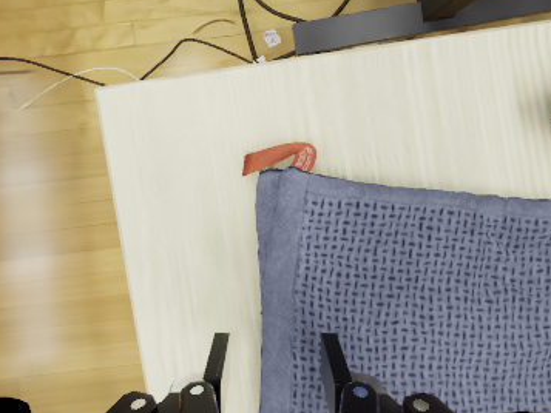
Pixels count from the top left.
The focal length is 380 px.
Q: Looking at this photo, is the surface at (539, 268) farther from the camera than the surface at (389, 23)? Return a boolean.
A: False
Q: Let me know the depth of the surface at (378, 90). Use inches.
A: 7.3 in
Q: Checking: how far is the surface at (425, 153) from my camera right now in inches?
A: 7.6 in
